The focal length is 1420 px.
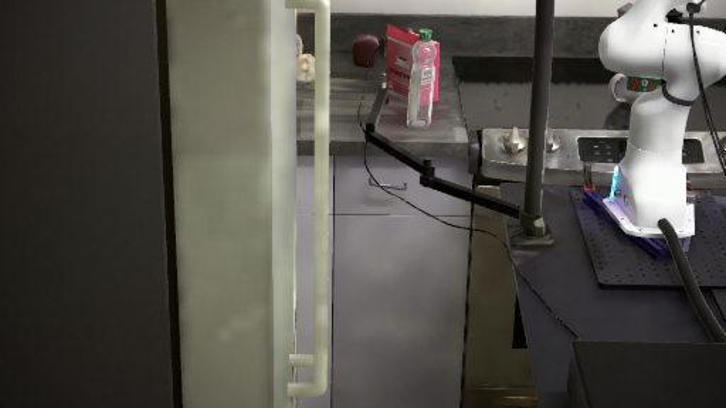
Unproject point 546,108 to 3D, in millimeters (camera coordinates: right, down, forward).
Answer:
(353, -184, 2724)

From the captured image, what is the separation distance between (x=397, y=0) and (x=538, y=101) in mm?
1141

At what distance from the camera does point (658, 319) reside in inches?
100.60

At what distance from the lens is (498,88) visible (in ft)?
11.629

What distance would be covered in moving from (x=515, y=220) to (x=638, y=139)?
30.6 cm

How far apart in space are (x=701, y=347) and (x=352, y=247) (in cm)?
123.9

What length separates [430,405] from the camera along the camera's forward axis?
355.6 cm

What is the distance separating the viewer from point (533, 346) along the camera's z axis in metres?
2.456

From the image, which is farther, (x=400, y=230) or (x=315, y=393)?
(x=400, y=230)

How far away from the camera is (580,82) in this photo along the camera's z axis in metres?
3.594

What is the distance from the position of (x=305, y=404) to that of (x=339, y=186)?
0.607 metres

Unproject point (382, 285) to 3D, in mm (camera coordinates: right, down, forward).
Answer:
(46, 196, 3409)

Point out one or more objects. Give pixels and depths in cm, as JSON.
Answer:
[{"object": "plastic bottle", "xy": [421, 89], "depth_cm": 326.4}, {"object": "dark red rounded container", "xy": [370, 43], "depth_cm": 364.9}]

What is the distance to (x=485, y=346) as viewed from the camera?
3443 millimetres

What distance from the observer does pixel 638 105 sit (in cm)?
280.8

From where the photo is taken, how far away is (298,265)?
133.25 inches

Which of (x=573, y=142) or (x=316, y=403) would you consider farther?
(x=316, y=403)

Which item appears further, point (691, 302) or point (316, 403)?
point (316, 403)
